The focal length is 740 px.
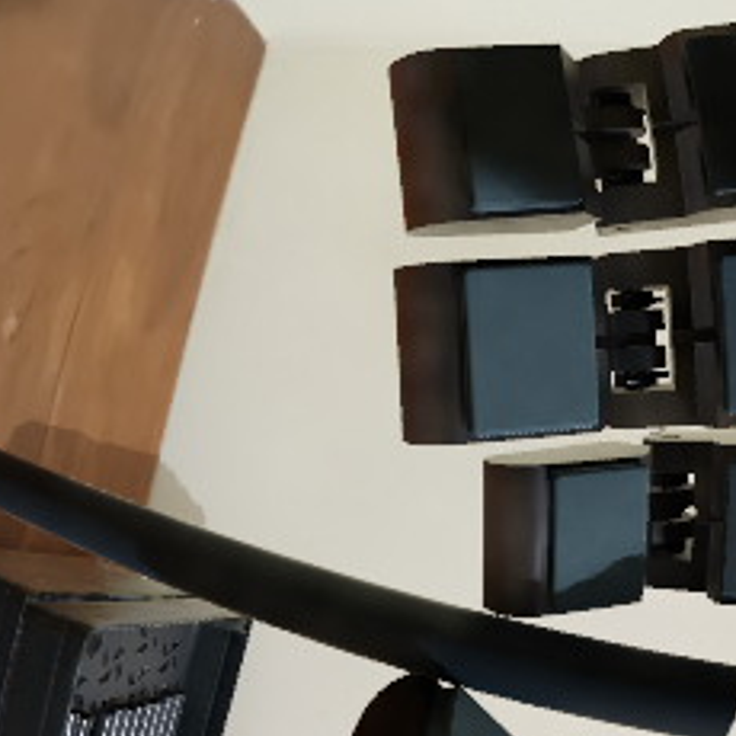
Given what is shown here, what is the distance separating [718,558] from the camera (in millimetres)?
108

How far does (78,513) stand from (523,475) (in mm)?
80

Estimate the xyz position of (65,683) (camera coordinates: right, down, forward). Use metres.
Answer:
(-0.150, 0.163, 0.331)

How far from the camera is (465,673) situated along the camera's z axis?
103 mm

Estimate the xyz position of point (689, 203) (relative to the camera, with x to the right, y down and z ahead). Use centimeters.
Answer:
(4.6, -2.2, 9.6)

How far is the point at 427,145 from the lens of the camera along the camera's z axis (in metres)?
0.095

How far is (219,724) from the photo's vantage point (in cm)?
50.1

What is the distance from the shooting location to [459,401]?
97mm

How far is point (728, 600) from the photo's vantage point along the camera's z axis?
0.107 metres

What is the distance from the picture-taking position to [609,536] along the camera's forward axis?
107mm

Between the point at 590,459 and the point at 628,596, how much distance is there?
0.023 m

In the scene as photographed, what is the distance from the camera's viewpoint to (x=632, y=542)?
0.107 m

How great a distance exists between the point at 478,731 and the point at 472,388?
0.166 ft
